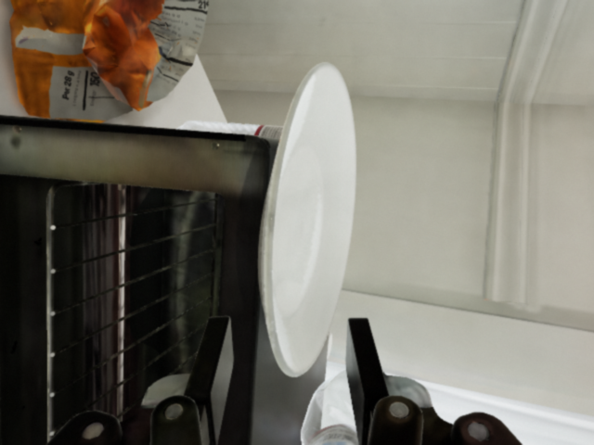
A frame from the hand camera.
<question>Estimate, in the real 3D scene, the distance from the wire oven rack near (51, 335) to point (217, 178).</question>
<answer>13.1 cm</answer>
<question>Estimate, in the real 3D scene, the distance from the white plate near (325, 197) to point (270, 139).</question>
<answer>8.6 cm</answer>
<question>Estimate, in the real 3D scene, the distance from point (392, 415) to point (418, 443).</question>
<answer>0.9 cm</answer>
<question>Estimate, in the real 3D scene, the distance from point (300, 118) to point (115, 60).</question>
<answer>16.2 cm</answer>
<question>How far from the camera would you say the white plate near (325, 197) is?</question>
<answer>30.7 cm</answer>
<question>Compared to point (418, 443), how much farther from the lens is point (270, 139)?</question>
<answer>12.7 cm</answer>
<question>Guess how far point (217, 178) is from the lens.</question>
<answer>22.6 cm</answer>
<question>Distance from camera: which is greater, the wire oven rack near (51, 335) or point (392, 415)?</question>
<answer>The wire oven rack near (51, 335)</answer>
